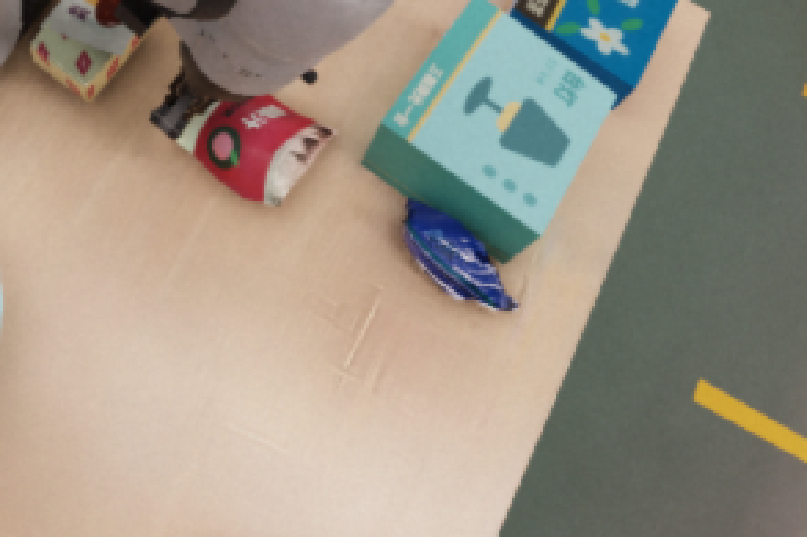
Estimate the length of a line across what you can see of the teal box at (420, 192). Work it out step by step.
True size ≈ 15.1 cm
Opposite edges: (366, 154), (514, 258)
Apparent size = √((514 - 366)² + (258 - 154)²) = 181 px
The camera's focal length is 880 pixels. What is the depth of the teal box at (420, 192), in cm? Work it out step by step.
Distance from the camera = focal length · true size / apparent size = 880 · 15.1 / 181 = 73.4 cm
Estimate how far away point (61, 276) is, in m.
0.629
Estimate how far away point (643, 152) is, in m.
0.840
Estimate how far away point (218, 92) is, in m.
0.556
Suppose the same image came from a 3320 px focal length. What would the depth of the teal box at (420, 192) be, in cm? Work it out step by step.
Distance from the camera = focal length · true size / apparent size = 3320 · 15.1 / 181 = 277.0 cm
